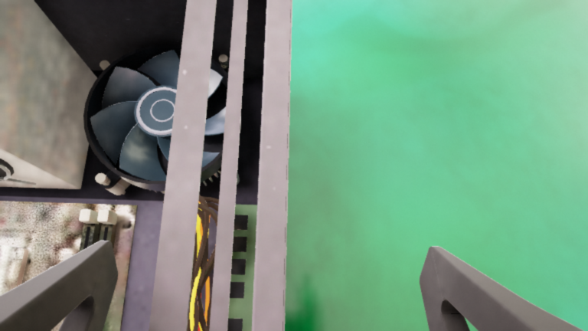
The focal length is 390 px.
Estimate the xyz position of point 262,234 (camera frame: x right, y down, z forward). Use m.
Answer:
(-0.009, 0.020, 0.112)

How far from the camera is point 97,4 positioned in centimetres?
22.0

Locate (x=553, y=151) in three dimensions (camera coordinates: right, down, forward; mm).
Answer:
(216, -12, 325)

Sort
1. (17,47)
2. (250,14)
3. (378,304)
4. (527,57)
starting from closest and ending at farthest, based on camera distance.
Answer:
(17,47), (250,14), (378,304), (527,57)

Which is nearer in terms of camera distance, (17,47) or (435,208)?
(17,47)

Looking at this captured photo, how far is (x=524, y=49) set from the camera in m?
0.35

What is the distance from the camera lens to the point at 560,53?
35.4 centimetres

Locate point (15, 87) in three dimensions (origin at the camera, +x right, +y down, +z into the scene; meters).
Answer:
(-0.137, -0.038, 0.192)

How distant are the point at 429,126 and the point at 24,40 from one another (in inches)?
11.07

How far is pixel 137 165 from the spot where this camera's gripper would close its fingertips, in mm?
148

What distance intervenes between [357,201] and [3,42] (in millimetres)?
236

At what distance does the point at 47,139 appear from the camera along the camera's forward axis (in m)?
0.22

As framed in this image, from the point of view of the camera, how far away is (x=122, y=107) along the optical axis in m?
0.24

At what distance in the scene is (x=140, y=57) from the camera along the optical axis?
252 millimetres

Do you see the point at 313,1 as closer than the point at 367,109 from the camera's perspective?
No

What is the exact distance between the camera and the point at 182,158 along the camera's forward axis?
0.396 feet

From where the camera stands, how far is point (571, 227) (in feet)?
1.01

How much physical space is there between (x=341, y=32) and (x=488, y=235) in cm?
20.7

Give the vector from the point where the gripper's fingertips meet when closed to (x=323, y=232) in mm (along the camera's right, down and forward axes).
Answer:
(29, 23, 180)

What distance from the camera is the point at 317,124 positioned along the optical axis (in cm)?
31.6

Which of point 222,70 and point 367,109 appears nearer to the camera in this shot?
point 222,70

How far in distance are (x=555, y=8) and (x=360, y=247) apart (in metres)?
0.30

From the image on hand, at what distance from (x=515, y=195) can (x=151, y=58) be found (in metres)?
0.29

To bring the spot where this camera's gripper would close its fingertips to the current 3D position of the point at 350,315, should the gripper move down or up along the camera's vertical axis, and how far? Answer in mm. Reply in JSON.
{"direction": "down", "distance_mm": 79}

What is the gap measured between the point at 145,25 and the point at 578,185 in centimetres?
34.8

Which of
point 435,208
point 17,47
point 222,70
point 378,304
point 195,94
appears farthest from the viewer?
point 435,208

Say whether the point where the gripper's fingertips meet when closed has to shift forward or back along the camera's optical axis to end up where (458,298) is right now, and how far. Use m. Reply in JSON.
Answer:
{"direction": "back", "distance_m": 0.019}
